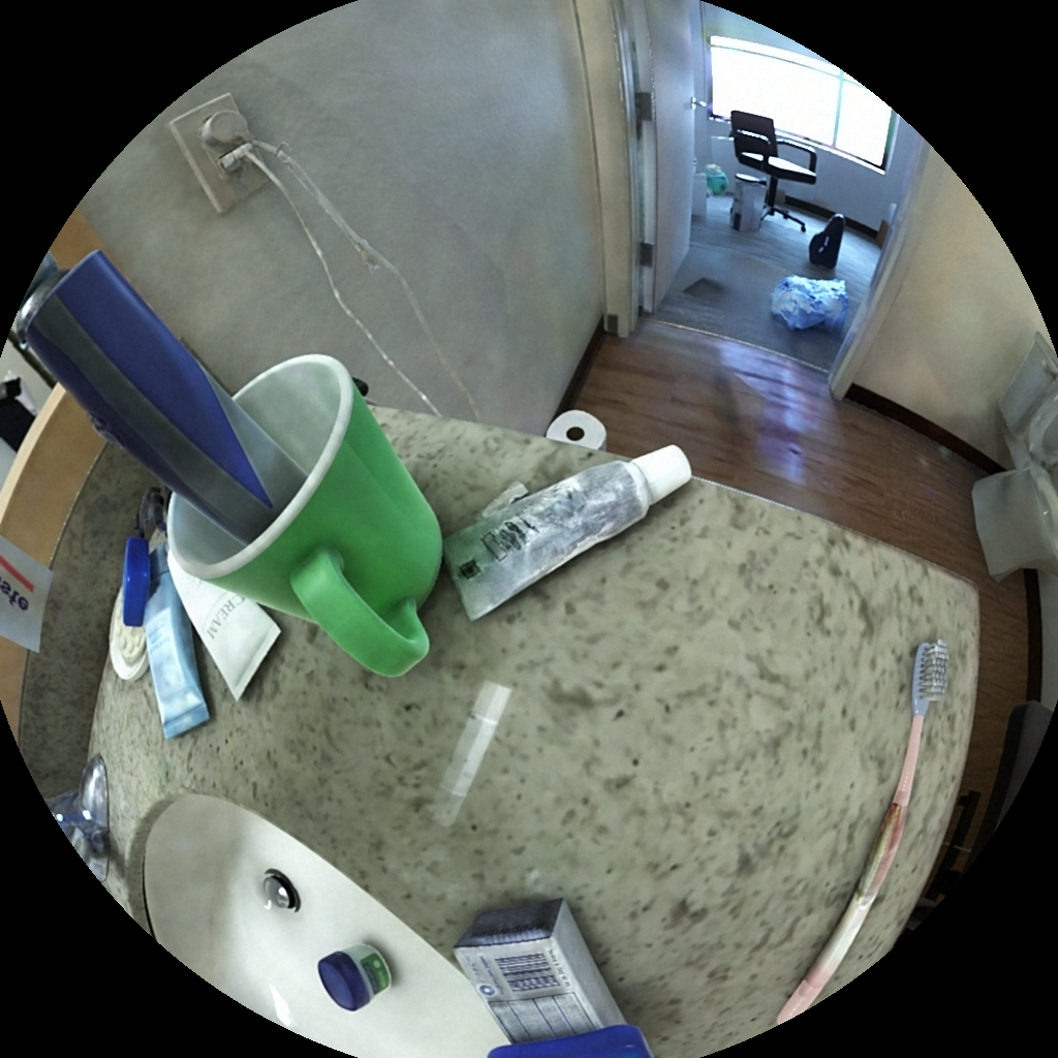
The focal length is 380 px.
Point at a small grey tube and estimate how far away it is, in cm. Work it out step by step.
Location: (531, 546)
Endpoints: (453, 582), (644, 480)
Apparent size = √((644 − 453)² + (582 − 480)²) = 217 px
Actual size ≈ 8.3 cm
Depth = focal length × actual size ÷ apparent size = 380 × 8.3 ÷ 217 = 14.5 cm
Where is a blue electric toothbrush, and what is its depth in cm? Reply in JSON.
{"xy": [207, 442], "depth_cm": 6.2}
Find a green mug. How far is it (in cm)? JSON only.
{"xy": [315, 551], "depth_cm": 8.2}
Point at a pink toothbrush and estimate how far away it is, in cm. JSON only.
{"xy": [931, 671], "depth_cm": 8.7}
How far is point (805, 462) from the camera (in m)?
1.062
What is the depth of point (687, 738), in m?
0.113
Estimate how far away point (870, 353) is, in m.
0.920
